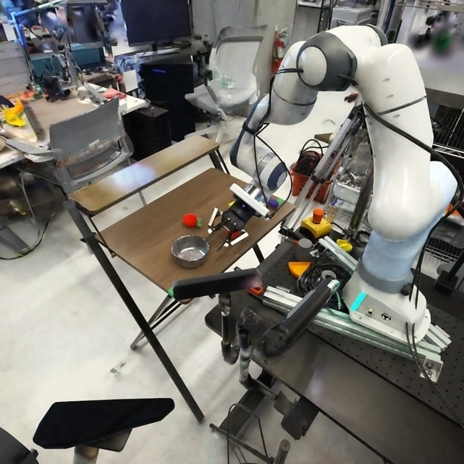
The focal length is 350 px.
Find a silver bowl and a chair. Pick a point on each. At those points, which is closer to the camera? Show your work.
Silver bowl: at (190, 250), depth ≈ 117.9 cm
Chair: at (92, 137), depth ≈ 187.6 cm
Comparison: 117.9 < 187.6
Closer: silver bowl
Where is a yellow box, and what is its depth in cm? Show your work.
Location: (319, 229)
Opposite edges: (306, 237), (325, 219)
Size in pixels = sqrt((325 - 306)^2 + (237 - 219)^2) = 26 px
Physical size ≈ 9.0 cm
Distance = focal length * physical size / size in pixels = 350 * 9.0 / 26 = 121.2 cm
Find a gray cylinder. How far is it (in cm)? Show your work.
Location: (306, 248)
Opposite edges: (300, 261), (306, 238)
Size in pixels = sqrt((306 - 300)^2 + (261 - 238)^2) = 24 px
Physical size ≈ 7.6 cm
Distance = focal length * physical size / size in pixels = 350 * 7.6 / 24 = 110.8 cm
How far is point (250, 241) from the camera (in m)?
1.223
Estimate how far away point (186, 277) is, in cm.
108.9
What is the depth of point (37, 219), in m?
2.375
